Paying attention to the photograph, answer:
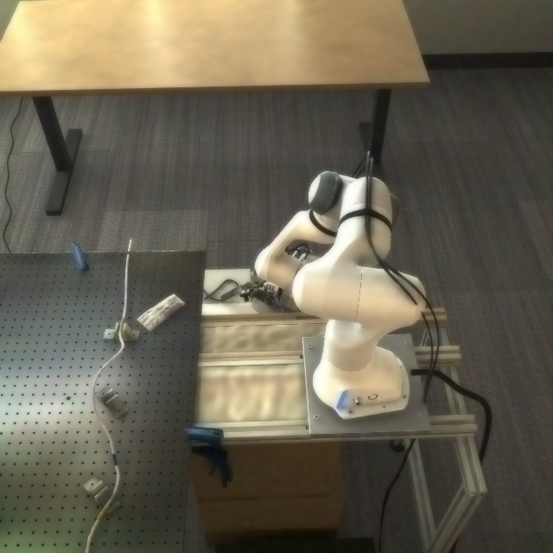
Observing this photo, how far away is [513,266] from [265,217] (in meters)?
1.17

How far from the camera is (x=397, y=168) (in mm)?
3333

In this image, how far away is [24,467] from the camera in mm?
1431

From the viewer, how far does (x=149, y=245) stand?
9.750ft

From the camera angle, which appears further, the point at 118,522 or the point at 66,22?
the point at 66,22

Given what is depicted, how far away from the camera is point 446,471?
2259mm

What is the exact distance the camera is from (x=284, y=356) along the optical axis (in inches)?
64.58

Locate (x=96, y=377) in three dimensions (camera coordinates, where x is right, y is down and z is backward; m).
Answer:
(-0.412, 0.230, -1.457)

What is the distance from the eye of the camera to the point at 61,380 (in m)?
1.58

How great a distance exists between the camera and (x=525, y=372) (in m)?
2.52

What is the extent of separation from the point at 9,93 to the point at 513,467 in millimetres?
2376

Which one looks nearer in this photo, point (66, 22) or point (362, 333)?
point (362, 333)

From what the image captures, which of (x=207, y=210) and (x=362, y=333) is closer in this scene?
(x=362, y=333)

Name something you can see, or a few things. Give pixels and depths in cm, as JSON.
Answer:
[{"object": "grey bracket fixture", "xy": [102, 497], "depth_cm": 135.8}, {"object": "blue bar clamp", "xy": [196, 434], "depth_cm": 145.7}]

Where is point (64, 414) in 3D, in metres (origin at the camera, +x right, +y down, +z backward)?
(-0.505, 0.328, -1.517)

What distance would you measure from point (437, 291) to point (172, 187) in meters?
1.41

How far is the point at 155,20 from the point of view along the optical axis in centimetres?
287.7

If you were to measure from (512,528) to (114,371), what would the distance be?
4.729 feet
